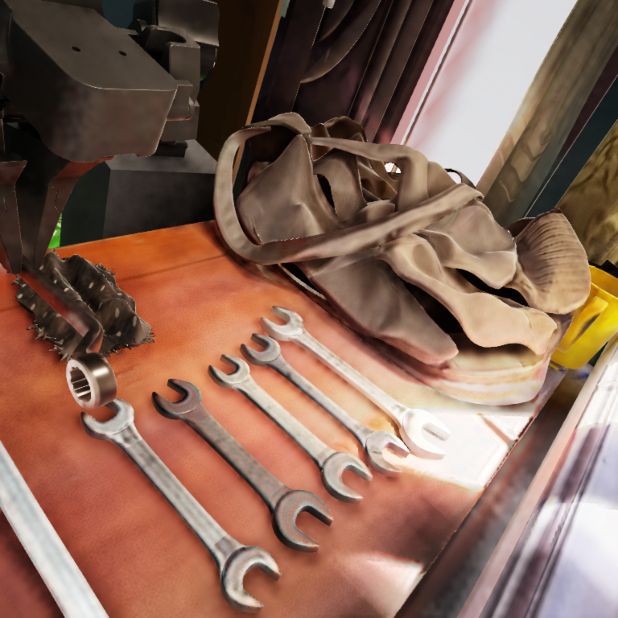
Question: hey which is further back, the long offset ring wrench at [77, 599] or the spot at pixel [389, 68]
Answer: the spot at pixel [389, 68]

Question: hey which is further back, the slim open end wrench at [368, 438] or the brown canvas bag at [325, 216]
Answer: the brown canvas bag

Question: hey which is further back, the dark offset ring wrench at [83, 368] or the dark open end wrench at [283, 523]
Answer: the dark open end wrench

Question: hey which is further back, the spot at pixel [303, 393] or the shiny open end wrench at [183, 502]
Answer: the spot at pixel [303, 393]

Question: hey which is further back, the spot at pixel [105, 472] or the spot at pixel [422, 113]
Answer: the spot at pixel [422, 113]

Question: hey which is further back, the spot at pixel [561, 179] or the spot at pixel [144, 524]
Answer: the spot at pixel [561, 179]

Question: From the camera, how far is the spot at pixel [253, 615]? A rough figure will do.
Answer: 23 cm

